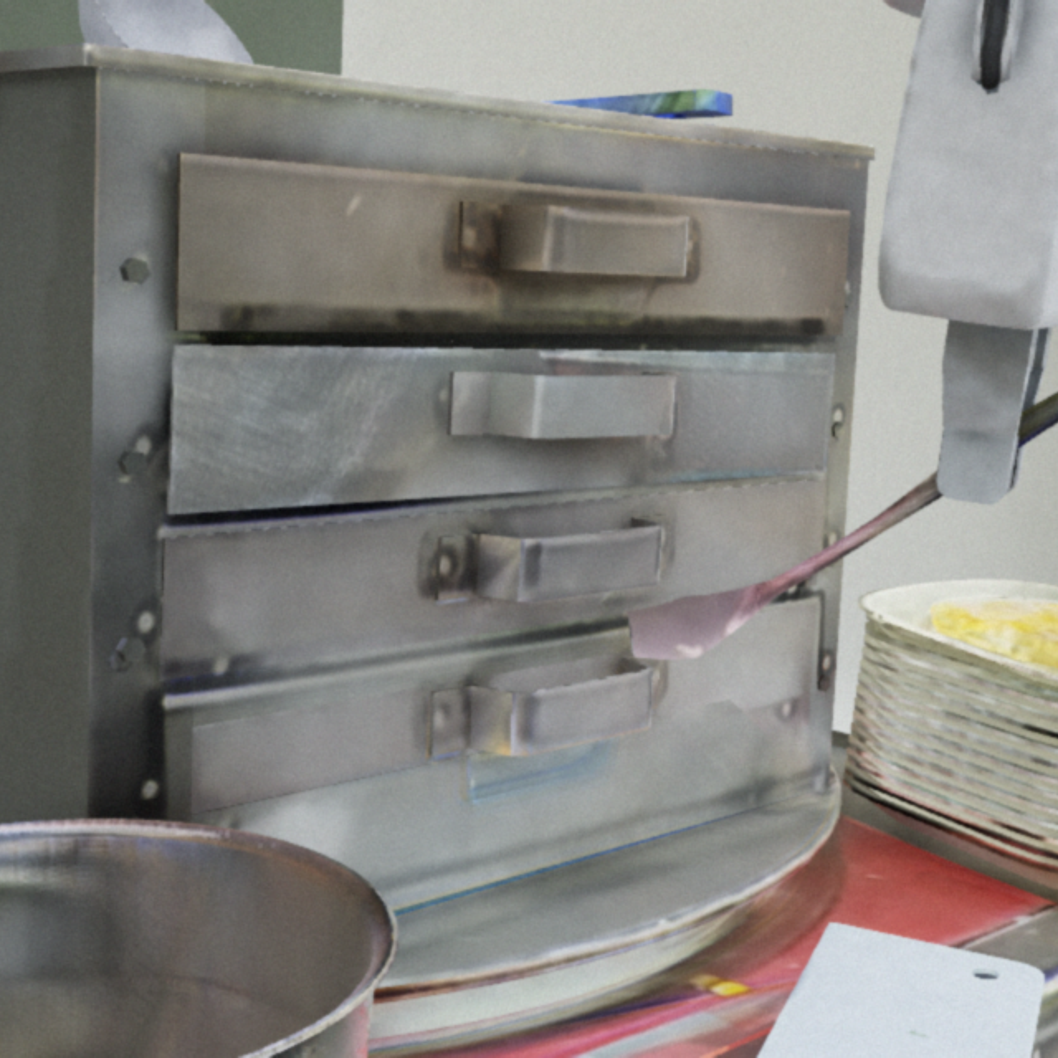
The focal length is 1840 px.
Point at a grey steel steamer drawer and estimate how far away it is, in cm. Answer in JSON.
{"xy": [762, 419], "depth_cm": 75.8}
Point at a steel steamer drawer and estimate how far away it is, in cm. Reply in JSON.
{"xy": [248, 263], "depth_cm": 56.5}
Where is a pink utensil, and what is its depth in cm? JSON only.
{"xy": [671, 627], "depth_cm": 50.3}
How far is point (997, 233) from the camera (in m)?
0.372
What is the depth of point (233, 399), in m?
0.569
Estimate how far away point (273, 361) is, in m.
0.578
